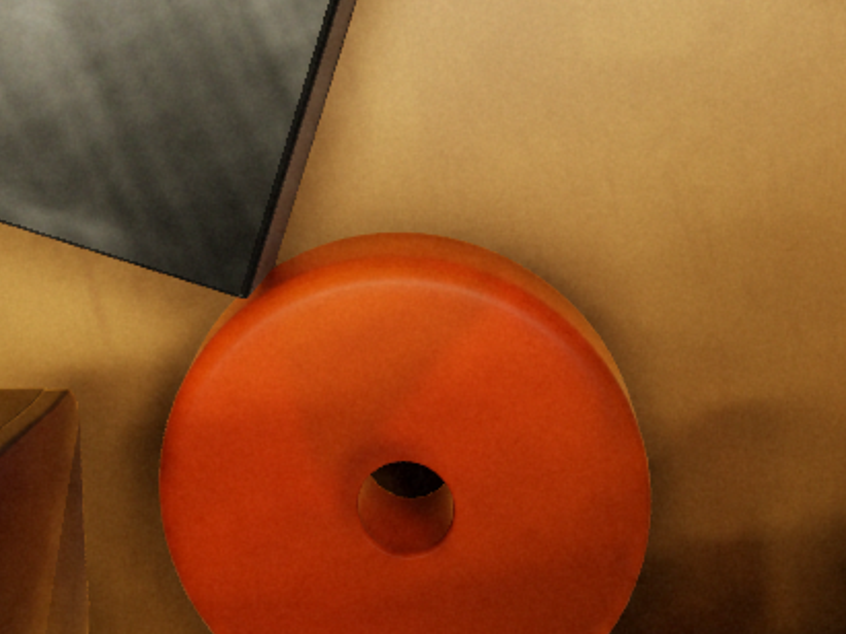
Operator: Required end-effector translation to pixel (620, 120)?
Robot: Right 0.012 m, then up 0.028 m, then forward 0.009 m.
Operator: Would the gripper have to move left or right to meet pixel (774, 40)?
Robot: Right.
Operator: Estimate depth: pixel (774, 40).
Robot: Around 0.110 m.
Operator: wrist cam: pixel (774, 40) above or below the jaws' center line, how far
Robot: Up 0.034 m.
